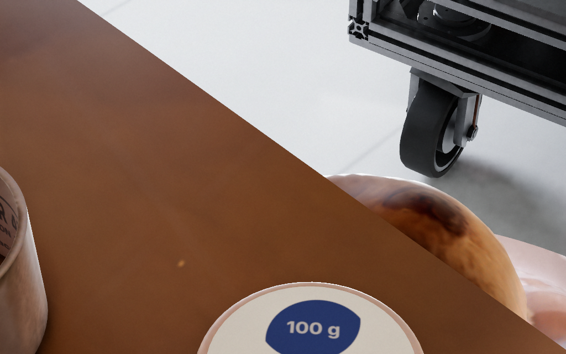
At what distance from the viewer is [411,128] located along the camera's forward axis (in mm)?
1449

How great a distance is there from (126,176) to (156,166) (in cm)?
1.3

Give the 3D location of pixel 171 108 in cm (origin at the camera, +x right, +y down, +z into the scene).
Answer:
(-4.9, -3.0, 51.9)

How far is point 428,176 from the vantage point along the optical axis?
1.493m

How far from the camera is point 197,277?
0.449 metres

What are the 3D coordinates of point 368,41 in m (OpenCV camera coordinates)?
(0.099, -0.157, 1.365)

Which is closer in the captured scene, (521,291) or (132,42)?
(521,291)

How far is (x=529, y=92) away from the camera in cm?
128.7

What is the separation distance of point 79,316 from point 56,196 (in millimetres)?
65

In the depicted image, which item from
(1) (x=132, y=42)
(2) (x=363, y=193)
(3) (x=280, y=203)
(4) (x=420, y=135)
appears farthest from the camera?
(4) (x=420, y=135)

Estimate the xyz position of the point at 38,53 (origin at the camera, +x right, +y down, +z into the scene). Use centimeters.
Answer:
(-11.3, -5.7, 54.7)

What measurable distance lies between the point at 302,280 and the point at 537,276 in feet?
0.584

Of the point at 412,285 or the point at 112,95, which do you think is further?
the point at 112,95

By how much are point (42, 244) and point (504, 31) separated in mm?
1006

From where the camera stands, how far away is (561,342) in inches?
20.29

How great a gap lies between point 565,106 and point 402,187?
0.803m

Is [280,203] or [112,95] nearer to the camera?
[280,203]

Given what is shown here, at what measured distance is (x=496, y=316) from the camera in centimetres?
43.6

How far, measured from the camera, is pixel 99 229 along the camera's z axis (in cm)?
46.7

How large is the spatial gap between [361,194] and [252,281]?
8.7 centimetres

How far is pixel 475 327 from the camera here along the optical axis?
0.432 metres

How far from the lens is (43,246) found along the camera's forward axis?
0.460m

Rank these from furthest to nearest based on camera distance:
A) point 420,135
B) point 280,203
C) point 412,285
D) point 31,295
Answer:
point 420,135 > point 280,203 > point 412,285 > point 31,295
